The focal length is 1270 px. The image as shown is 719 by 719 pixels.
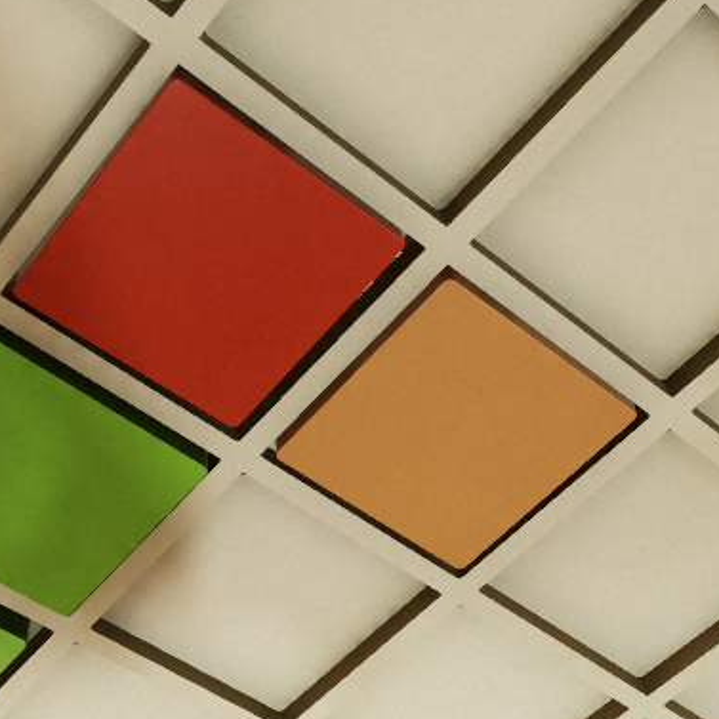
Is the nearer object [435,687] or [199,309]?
[199,309]

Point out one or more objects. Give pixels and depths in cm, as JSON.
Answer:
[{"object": "red square tile", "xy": [252, 273], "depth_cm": 11.1}, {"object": "orange square tile", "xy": [491, 391], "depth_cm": 12.0}]

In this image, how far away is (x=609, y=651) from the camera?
0.146m

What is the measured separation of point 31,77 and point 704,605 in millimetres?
92

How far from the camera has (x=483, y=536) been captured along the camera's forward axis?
13.0 cm

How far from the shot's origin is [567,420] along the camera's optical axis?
0.123 m

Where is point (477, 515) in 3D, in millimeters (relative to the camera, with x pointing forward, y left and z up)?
(128, -12, -16)

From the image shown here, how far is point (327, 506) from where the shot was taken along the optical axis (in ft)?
0.420

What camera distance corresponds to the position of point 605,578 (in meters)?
0.140

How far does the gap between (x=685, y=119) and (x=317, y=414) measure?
0.041 metres

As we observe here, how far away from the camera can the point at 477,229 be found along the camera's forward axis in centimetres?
11.3

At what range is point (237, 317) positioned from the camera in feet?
0.371

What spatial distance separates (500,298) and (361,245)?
1.5cm

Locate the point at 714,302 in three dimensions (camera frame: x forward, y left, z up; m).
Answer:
(0.122, -0.033, 0.005)

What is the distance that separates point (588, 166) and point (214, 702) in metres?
0.072

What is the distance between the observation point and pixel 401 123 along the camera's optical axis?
109mm

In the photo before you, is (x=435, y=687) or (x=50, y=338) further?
(x=435, y=687)
